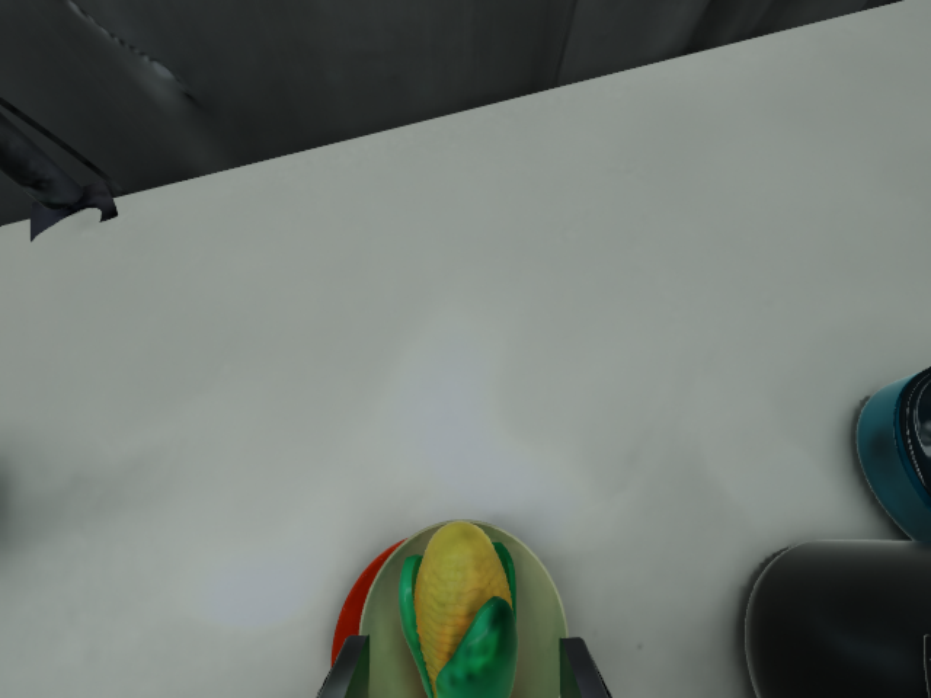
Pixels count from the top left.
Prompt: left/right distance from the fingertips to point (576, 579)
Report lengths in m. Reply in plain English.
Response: The lateral move that lines the hand up with point (576, 579) is 0.057 m to the right.

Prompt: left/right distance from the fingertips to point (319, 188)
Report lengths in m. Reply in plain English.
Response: The lateral move that lines the hand up with point (319, 188) is 0.115 m to the left.

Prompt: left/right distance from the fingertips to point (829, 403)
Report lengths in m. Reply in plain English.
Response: The lateral move that lines the hand up with point (829, 403) is 0.224 m to the right.

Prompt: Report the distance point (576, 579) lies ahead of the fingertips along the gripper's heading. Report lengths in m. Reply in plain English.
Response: The approach-axis offset between the TCP and point (576, 579) is 0.076 m.

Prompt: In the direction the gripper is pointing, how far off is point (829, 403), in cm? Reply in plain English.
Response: The fingertips would come level with point (829, 403) after a forward move of 10.5 cm.

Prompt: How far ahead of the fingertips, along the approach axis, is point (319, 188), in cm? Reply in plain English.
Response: Along the gripper's pointing direction, point (319, 188) lies ahead of the fingertips by 15.1 cm.

